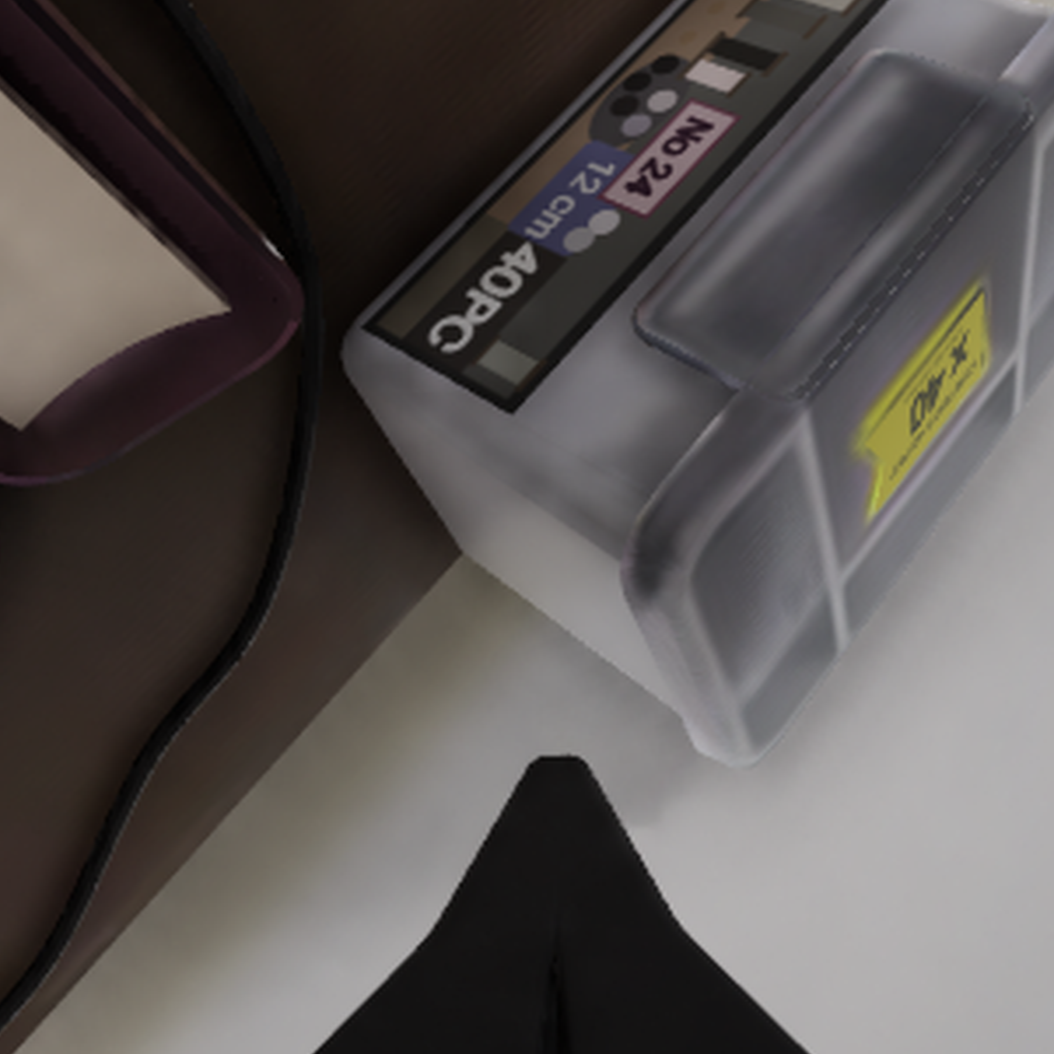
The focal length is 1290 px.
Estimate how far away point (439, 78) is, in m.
0.223
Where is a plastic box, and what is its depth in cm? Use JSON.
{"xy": [751, 467], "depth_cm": 19.0}
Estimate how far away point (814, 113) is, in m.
0.225
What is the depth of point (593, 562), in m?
0.210
